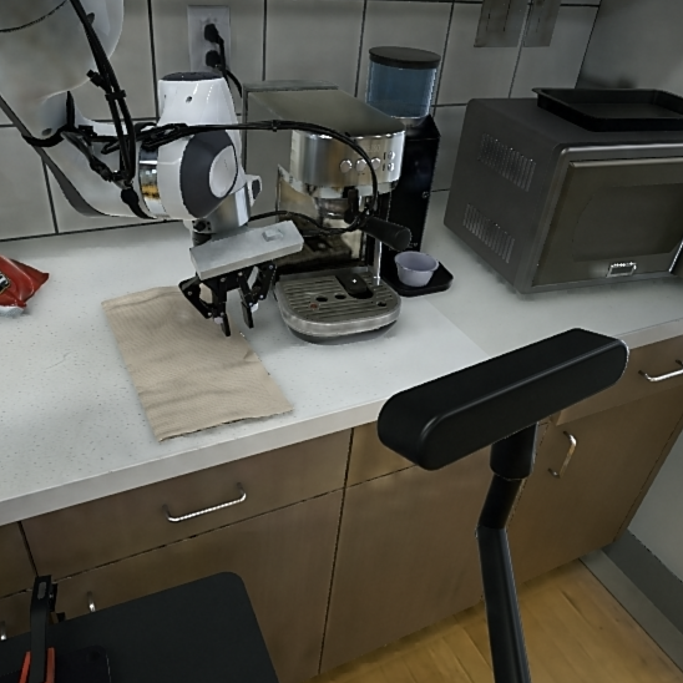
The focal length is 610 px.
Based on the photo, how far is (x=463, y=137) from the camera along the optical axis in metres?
1.171

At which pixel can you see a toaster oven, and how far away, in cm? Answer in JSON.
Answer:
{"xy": [653, 214], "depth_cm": 105.8}

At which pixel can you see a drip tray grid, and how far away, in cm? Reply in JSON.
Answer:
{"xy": [314, 288], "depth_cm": 96.2}

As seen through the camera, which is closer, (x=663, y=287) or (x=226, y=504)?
(x=226, y=504)

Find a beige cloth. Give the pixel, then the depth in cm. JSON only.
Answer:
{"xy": [203, 382], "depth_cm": 80.3}

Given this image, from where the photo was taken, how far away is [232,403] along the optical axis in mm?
774

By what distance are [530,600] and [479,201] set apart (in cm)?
103.3

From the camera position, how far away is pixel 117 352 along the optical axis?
2.811 feet

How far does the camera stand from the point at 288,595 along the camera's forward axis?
1.052 m

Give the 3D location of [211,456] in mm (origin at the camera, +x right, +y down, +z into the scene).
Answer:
(-158, 140, 738)

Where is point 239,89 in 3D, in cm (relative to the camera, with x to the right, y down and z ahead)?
(-17.0, -42.1, 101.7)

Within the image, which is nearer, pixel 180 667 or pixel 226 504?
pixel 180 667

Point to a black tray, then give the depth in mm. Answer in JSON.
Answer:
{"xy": [612, 105], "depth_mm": 1176}

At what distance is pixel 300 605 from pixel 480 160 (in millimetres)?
865

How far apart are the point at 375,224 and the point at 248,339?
0.260 metres

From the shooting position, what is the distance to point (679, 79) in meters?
1.279

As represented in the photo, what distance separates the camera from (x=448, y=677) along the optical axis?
1387 mm

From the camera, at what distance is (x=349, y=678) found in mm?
1361

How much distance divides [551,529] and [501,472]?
119.0 centimetres

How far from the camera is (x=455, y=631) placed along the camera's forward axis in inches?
58.24
